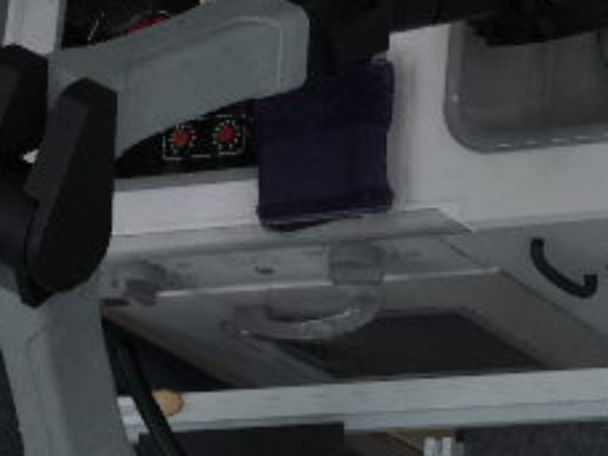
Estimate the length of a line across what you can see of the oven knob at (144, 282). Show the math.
Physical size ≈ 4.1 cm
Endpoints: (109, 274), (165, 288)
Size in the image = √((165 - 109)² + (288 - 274)²) = 58 px
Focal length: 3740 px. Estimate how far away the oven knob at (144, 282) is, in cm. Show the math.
Depth = focal length × physical size / size in the image = 3740 × 4.1 / 58 = 264.4 cm
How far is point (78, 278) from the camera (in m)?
2.239
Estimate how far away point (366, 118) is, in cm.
253.4
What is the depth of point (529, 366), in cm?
283.5
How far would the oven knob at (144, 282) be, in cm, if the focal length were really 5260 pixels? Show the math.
Depth = focal length × physical size / size in the image = 5260 × 4.1 / 58 = 371.8 cm
